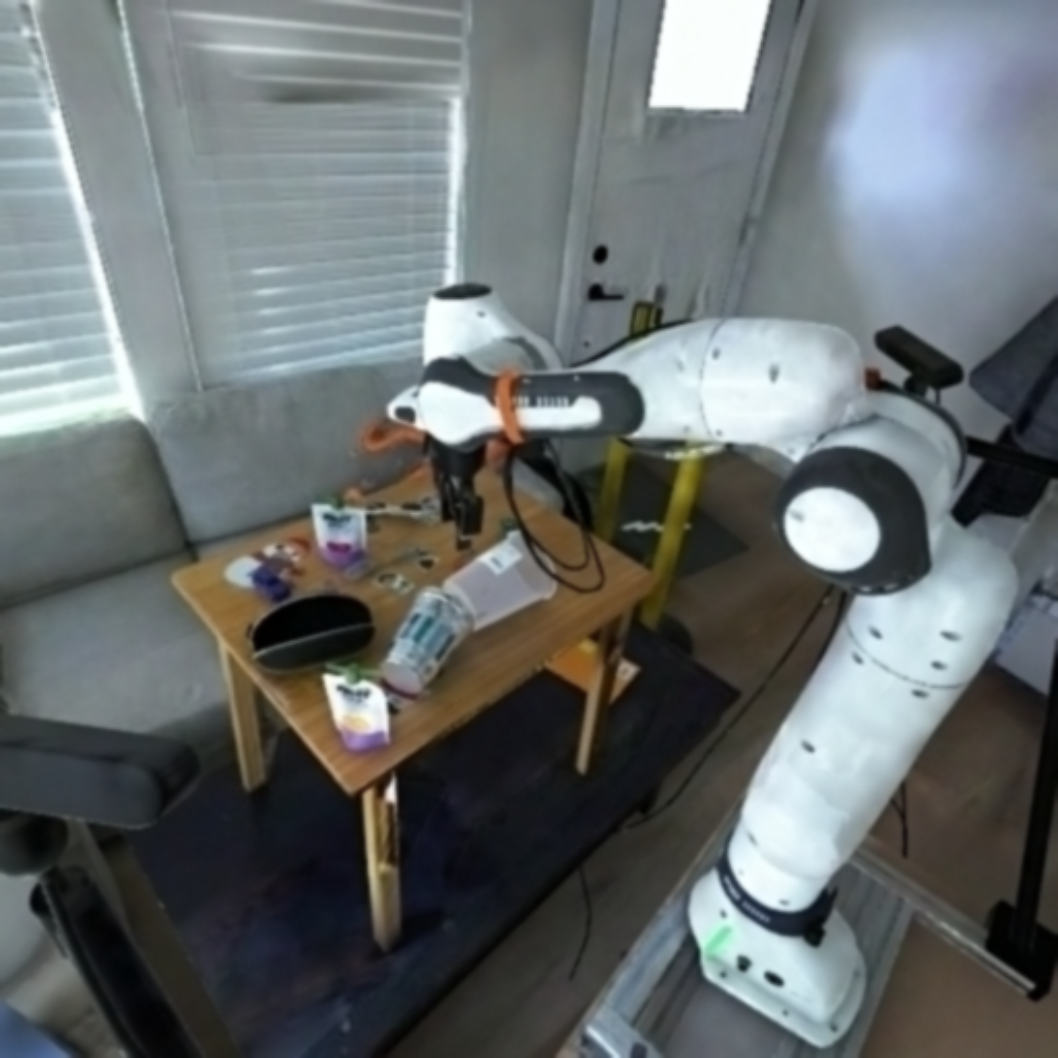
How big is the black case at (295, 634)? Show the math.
Real size ≈ 16.5 cm
Opposite edges: (252, 647), (371, 613)
Size in pixels = √((371 − 252)² + (647 − 613)²) = 124 px
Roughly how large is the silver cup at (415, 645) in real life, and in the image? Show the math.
Real size ≈ 14.4 cm
Opposite edges: (386, 681), (456, 597)
Size in pixels = √((456 − 386)² + (681 − 597)²) = 109 px
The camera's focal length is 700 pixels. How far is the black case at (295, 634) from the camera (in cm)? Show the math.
Depth = focal length × real size ÷ size in pixels = 700 × 16.5 ÷ 124 = 93.1 cm
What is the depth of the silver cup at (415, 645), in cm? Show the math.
Depth = focal length × real size ÷ size in pixels = 700 × 14.4 ÷ 109 = 92.5 cm
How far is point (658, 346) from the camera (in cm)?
61.0
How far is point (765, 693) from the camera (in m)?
2.24
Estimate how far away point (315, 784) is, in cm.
139.7
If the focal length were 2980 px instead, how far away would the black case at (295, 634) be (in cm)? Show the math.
Depth = focal length × real size ÷ size in pixels = 2980 × 16.5 ÷ 124 = 396.5 cm
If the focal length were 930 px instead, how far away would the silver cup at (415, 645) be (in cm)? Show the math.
Depth = focal length × real size ÷ size in pixels = 930 × 14.4 ÷ 109 = 122.9 cm
